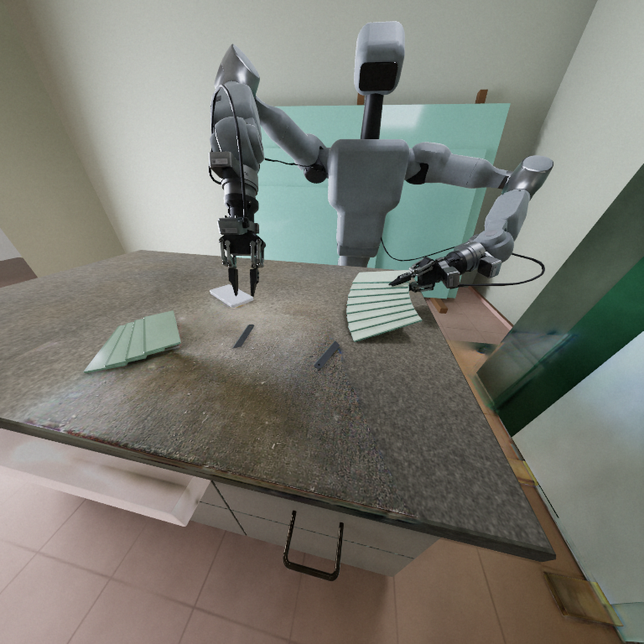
**Question:** Is the wooden support block at 570,590 out past 30 cm from the camera?
**Answer:** Yes.

**Question:** Is the spot at 361,308 out past 95 cm from the camera?
**Answer:** No.

**Question:** Is the spot at 265,129 out past 140 cm from the camera?
**Answer:** No.

**Question:** Is the spot at 23,303 out past 33 cm from the camera?
**Answer:** Yes.

**Question:** Is the spot at 282,137 out past 29 cm from the camera?
**Answer:** Yes.

**Question:** Is the spot at 293,199 out past 90 cm from the camera?
**Answer:** Yes.

**Question:** Can you estimate how far the wooden support block at 570,590 is from the spot at 293,199, in cm?
**Answer:** 268.1 cm.

